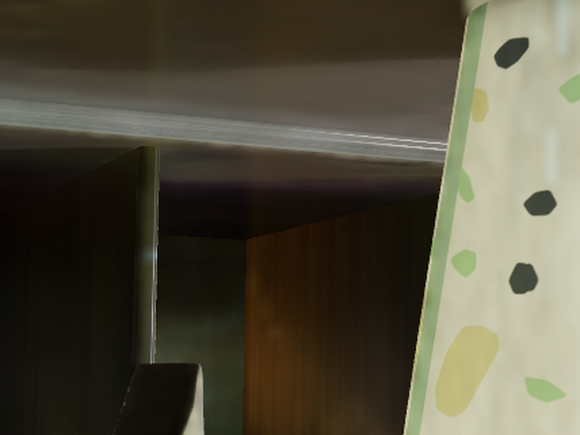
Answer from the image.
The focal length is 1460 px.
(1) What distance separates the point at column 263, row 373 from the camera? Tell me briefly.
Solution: Approximately 65.0 centimetres.
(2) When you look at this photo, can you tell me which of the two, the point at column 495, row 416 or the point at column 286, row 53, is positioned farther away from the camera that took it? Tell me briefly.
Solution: The point at column 286, row 53 is deeper.
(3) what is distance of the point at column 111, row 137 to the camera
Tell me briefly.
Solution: Approximately 40.4 centimetres.
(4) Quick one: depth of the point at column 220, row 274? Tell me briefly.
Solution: I'd say 67.8 centimetres.
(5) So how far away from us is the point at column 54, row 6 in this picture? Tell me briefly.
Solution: I'd say 28.4 centimetres.
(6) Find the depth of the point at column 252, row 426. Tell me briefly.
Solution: Estimated at 65.9 centimetres.
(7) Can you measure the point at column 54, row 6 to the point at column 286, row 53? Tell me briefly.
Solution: ~5.7 centimetres
